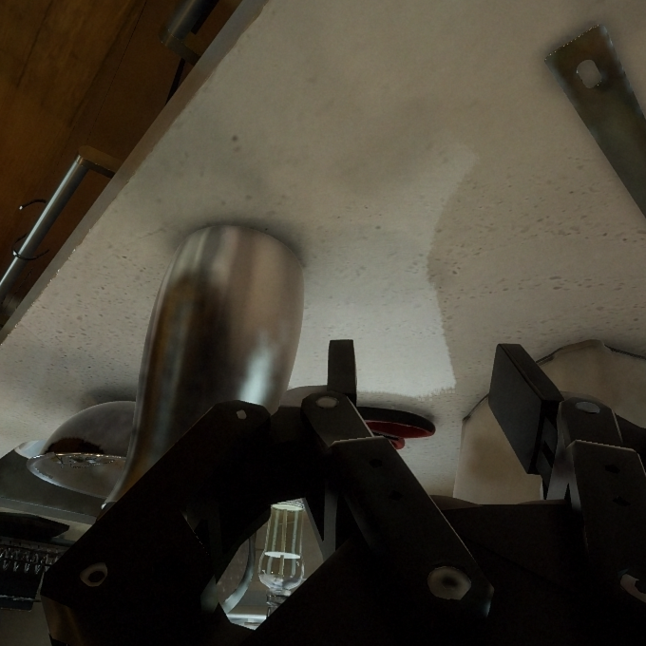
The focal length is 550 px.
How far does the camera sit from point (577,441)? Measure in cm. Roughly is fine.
Maybe 10 cm.
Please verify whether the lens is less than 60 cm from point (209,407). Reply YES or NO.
YES
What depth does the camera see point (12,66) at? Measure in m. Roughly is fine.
The camera is 1.31 m from point (12,66).
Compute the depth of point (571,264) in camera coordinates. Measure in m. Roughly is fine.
0.33 m or so.
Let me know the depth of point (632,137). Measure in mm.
Depth: 244 mm.
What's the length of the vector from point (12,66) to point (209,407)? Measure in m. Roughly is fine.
Around 1.40 m, point to point.
